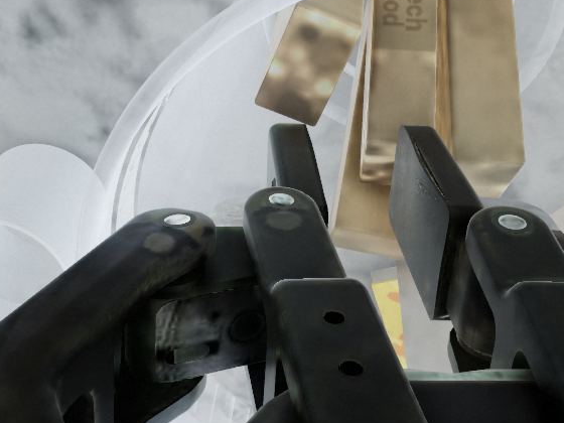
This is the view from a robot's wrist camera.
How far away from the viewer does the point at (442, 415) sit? Somewhere near 96 millimetres.
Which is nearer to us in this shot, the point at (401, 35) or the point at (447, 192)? The point at (447, 192) is closest.
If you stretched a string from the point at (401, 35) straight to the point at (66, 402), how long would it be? ~123 millimetres
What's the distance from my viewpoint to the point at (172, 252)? Depth: 114 millimetres.
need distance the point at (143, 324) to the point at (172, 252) About 14 millimetres apart.
